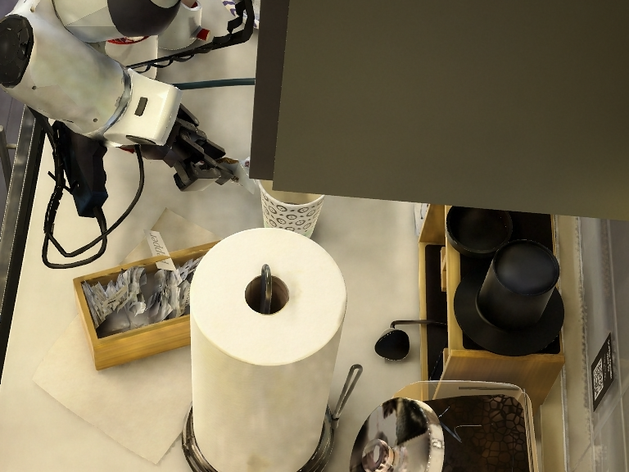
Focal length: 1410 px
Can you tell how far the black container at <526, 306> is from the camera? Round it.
1.4 meters
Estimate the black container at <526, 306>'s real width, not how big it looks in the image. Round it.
0.1 meters
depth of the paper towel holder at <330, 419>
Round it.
1.5 meters
